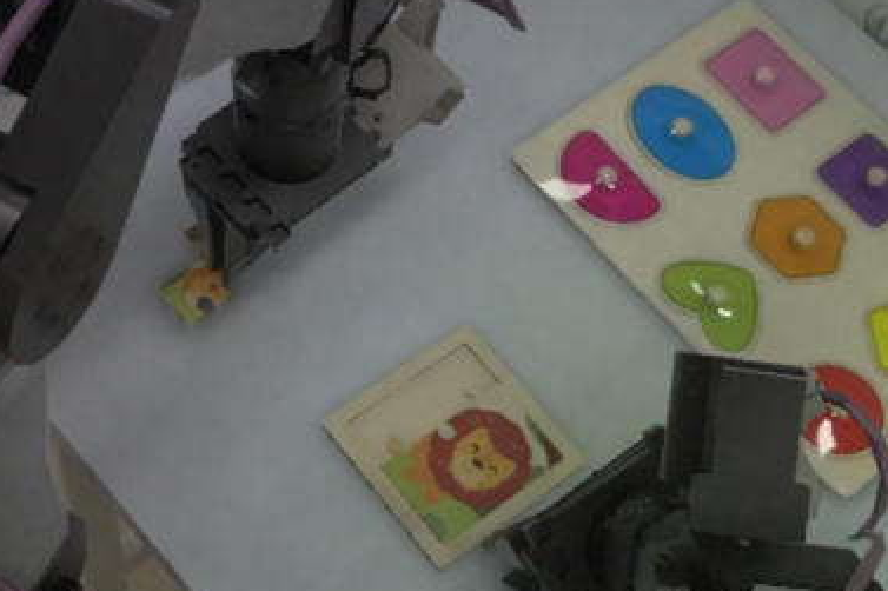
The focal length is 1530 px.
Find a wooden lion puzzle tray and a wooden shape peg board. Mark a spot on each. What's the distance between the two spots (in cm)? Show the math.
Wooden lion puzzle tray: at (420, 408), depth ≈ 88.4 cm
Wooden shape peg board: at (797, 255), depth ≈ 95.5 cm
Offset in the image plane ≈ 25.2 cm
Depth offset = 95.5 - 88.4 = 7.1 cm
Straight-line distance = sqrt(offset in the image plane^2 + depth offset^2) = sqrt(25.2^2 + 7.1^2) = 26.2 cm
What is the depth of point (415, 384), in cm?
89.1
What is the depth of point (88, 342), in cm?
88.1
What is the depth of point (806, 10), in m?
1.073
